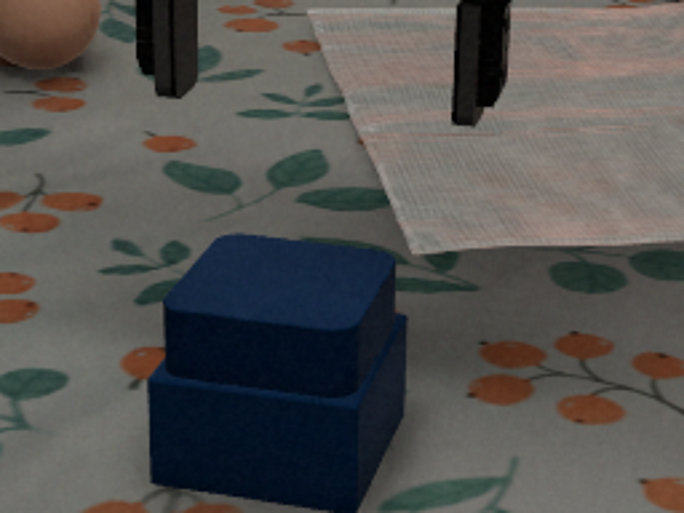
### Depth of the white pouch located at (623, 113) minus depth of the blue block located at (265, 386)? Roughly is fine. Don't use digits.
thirty-two centimetres

### Pixel (402, 265) further away than the peach ball located at (46, 33)? Yes or no?
no

### distance from the blue block located at (265, 386) to the peach ball located at (46, 33)? Roughly is fine. Don't use digits.
forty-one centimetres

### Is pixel (602, 452) nearer than 110 centimetres to the camera or not? Yes or no?
yes

### In terms of distance to the camera, which is greater: pixel (54, 86) or pixel (583, 500)?
pixel (54, 86)

### Is pixel (62, 161) nearer to the camera than pixel (420, 500), or the other way round?
pixel (420, 500)

